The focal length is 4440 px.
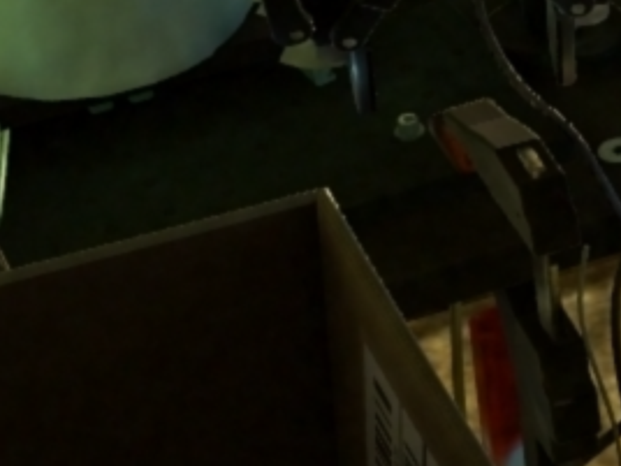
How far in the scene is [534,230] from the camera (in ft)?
5.91

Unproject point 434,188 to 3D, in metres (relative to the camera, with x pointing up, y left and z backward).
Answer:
(0.019, -0.052, -1.871)

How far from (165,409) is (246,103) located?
1.228ft

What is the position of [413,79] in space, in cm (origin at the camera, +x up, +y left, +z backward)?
(6.7, -4.5, -193.8)

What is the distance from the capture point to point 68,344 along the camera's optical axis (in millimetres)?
1563

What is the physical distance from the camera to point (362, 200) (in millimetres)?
1863

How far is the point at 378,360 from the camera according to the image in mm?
1520

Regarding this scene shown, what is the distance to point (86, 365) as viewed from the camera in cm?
156.8

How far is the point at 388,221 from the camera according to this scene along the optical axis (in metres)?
1.87

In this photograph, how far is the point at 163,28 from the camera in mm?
1897

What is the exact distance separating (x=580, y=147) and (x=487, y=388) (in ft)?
0.49

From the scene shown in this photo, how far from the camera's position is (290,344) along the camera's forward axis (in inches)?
62.66

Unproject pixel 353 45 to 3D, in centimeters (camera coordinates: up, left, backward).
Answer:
(6.3, -1.4, -149.6)

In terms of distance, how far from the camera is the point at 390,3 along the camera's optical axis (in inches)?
58.14
